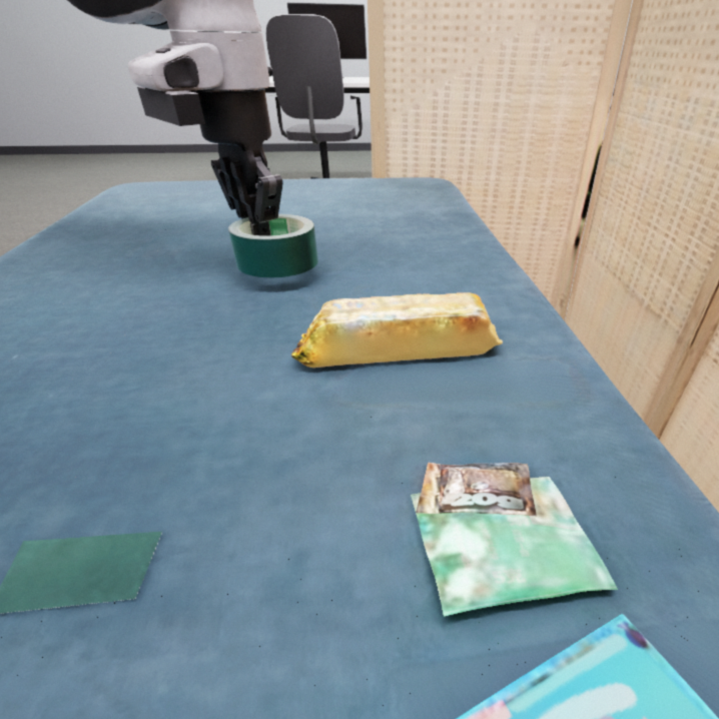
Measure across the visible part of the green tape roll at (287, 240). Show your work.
Real size: about 9.6 cm
Opposite edges: (233, 250), (316, 242)
Size in pixels = sqrt((316 - 233)^2 + (250 - 242)^2) = 83 px
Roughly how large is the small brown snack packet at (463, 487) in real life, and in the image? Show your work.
Real size: about 7.3 cm
Opposite edges: (422, 486), (531, 489)
Size in pixels = sqrt((531 - 422)^2 + (489 - 486)^2) = 109 px
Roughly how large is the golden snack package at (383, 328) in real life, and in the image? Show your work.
Real size: about 17.8 cm
Opposite edges: (302, 335), (490, 320)
Size in pixels = sqrt((490 - 302)^2 + (335 - 320)^2) = 189 px
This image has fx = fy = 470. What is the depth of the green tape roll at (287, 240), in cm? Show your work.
Distance = focal length * real size / size in pixels = 470 * 9.6 / 83 = 54.4 cm
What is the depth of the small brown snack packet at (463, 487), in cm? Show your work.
Distance = focal length * real size / size in pixels = 470 * 7.3 / 109 = 31.5 cm
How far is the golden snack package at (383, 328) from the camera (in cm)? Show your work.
Distance = focal length * real size / size in pixels = 470 * 17.8 / 189 = 44.3 cm
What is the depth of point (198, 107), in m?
0.45
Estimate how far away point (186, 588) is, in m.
0.26
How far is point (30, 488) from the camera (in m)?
0.32
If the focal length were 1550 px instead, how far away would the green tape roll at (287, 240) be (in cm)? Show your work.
Distance = focal length * real size / size in pixels = 1550 * 9.6 / 83 = 179.3 cm
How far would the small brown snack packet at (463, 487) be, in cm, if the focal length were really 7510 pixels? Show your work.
Distance = focal length * real size / size in pixels = 7510 * 7.3 / 109 = 503.0 cm
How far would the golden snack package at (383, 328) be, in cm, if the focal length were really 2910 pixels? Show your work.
Distance = focal length * real size / size in pixels = 2910 * 17.8 / 189 = 274.1 cm
